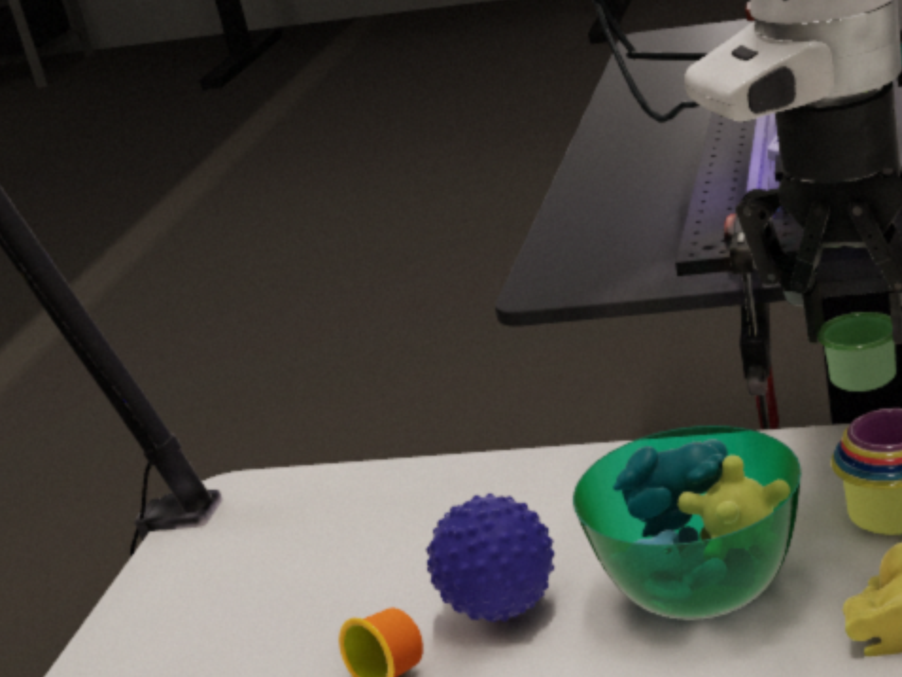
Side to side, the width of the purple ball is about 8.2 cm.
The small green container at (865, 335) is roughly 4.5 cm across.
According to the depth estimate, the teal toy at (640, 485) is 105.4 cm from the camera.
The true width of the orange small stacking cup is 5.5 cm.
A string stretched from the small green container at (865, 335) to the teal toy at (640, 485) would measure 18.5 cm.
